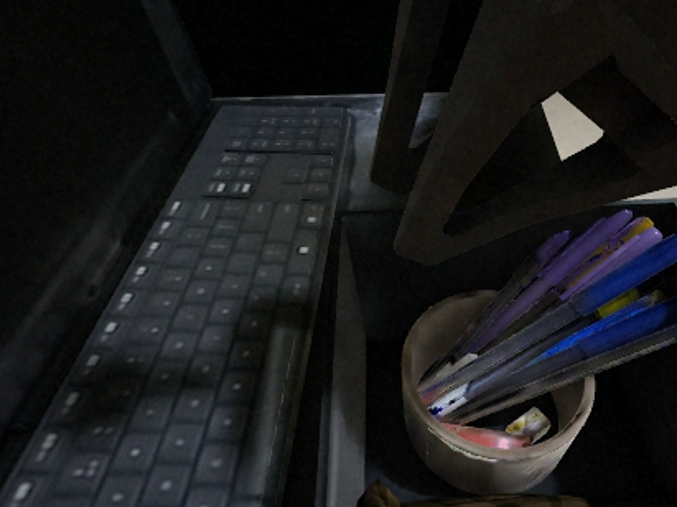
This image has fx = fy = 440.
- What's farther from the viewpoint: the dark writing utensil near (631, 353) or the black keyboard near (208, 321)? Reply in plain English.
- The black keyboard is farther.
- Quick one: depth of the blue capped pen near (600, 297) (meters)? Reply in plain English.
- Approximately 0.171 meters.
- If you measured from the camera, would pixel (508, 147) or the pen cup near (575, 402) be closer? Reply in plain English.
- the pen cup near (575, 402)
